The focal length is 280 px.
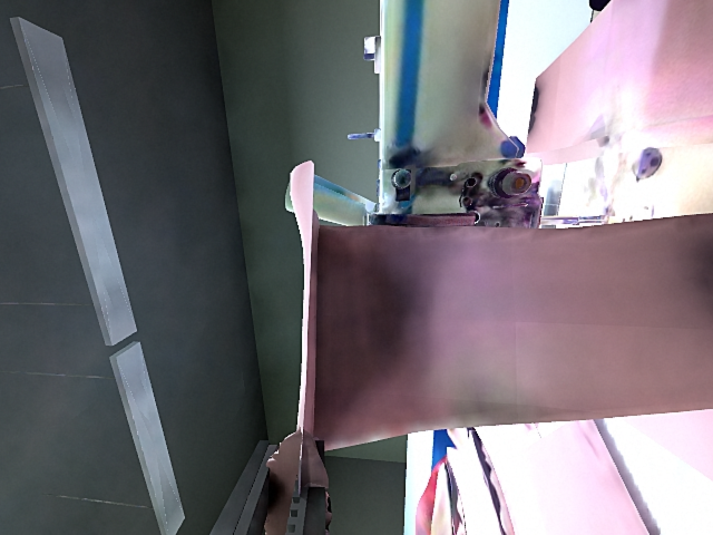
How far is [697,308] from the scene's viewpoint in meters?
0.182

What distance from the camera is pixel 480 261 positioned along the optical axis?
0.204m

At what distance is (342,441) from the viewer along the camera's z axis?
0.196 m

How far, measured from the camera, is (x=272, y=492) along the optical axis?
7.9 cm

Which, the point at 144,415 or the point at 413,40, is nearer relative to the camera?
the point at 413,40

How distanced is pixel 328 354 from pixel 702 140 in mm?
310

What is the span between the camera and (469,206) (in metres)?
0.261

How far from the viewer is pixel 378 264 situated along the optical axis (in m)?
0.211

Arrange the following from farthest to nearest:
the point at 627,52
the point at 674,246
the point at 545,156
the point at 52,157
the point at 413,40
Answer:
1. the point at 52,157
2. the point at 545,156
3. the point at 627,52
4. the point at 413,40
5. the point at 674,246

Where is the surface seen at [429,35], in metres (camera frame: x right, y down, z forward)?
(0.054, -0.177, 0.218)

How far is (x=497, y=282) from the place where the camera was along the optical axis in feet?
0.657

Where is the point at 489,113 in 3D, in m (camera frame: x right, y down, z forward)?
(0.109, -0.128, 0.241)

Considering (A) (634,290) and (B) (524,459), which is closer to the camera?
(A) (634,290)

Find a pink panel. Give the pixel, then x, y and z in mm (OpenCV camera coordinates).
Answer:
(484, 332), at (85, 44, 197)

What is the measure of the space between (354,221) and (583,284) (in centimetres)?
20.1

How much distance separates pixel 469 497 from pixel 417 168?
2.411 ft

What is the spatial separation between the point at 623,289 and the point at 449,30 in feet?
0.711

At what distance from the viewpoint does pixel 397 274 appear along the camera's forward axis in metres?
0.208
